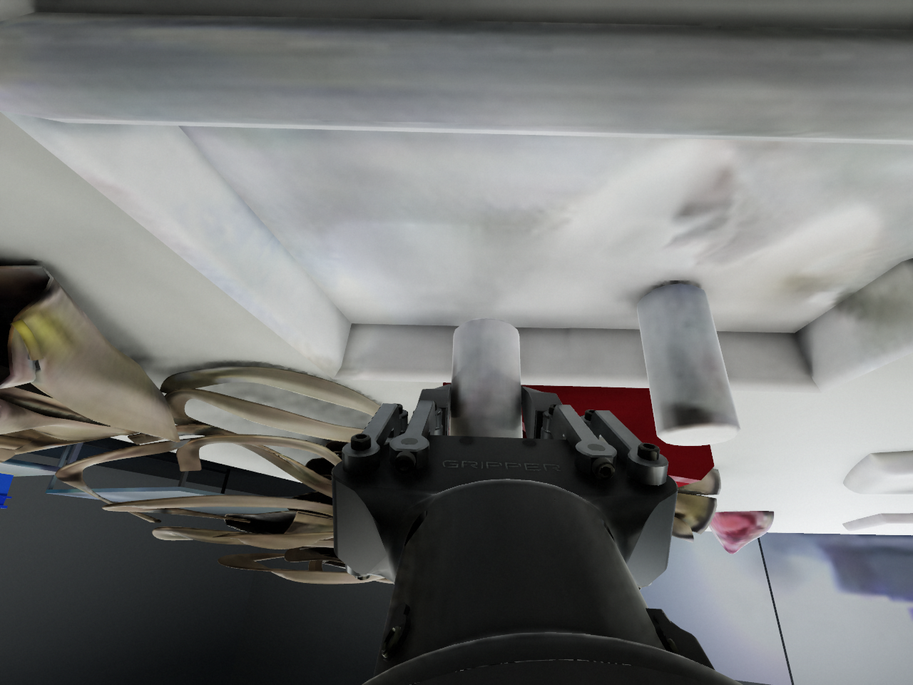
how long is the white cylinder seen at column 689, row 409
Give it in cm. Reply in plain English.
Tip to tip, the white cylinder seen at column 689, row 409 measures about 8.2 cm.
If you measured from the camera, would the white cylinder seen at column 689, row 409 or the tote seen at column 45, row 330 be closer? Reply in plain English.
Comparing the white cylinder seen at column 689, row 409 and the tote seen at column 45, row 330, the smaller distance from the camera belongs to the white cylinder.
